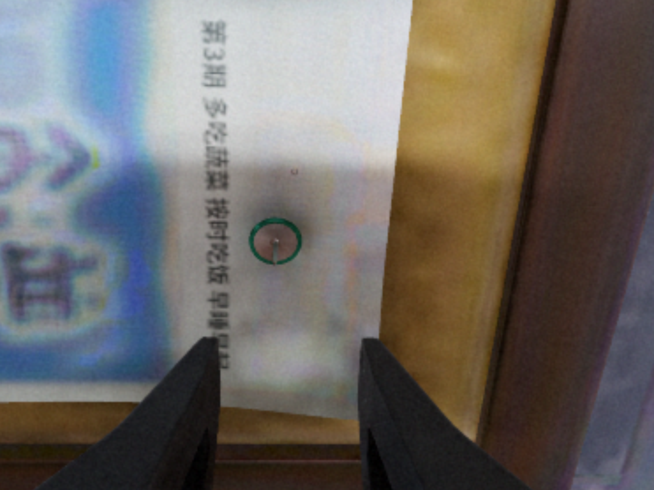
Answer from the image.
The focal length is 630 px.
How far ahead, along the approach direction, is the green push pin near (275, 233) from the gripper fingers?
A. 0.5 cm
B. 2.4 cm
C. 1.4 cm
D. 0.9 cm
B
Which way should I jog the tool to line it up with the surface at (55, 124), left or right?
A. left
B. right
A
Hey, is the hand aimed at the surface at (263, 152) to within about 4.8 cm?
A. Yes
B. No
A
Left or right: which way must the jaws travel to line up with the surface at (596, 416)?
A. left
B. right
B
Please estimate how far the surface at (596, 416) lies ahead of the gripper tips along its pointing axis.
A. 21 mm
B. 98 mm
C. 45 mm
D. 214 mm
C
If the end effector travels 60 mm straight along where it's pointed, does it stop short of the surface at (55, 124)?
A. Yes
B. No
B
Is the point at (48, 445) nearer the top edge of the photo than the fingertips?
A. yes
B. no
B
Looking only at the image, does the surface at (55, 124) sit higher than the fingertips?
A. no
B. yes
B
